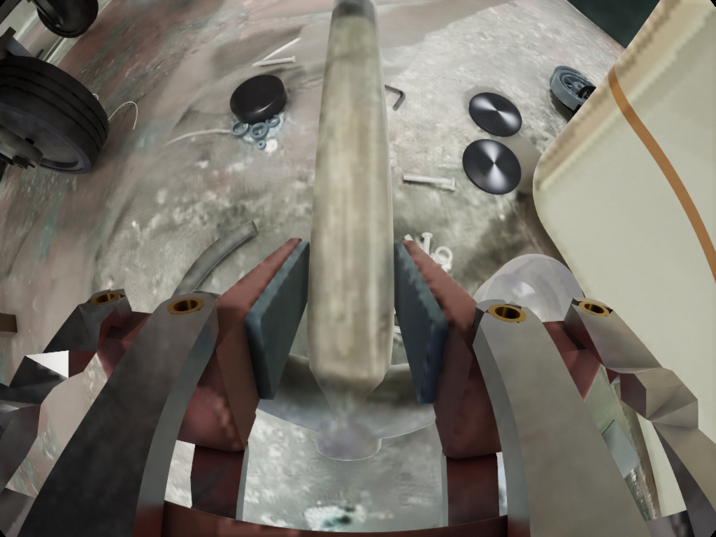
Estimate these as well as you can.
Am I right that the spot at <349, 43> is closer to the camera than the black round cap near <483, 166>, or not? Yes.
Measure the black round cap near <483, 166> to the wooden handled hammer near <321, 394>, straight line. Approximately 185 mm.
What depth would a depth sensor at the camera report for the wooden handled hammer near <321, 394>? Approximately 86 mm.
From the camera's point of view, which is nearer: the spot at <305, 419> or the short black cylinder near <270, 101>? The spot at <305, 419>.
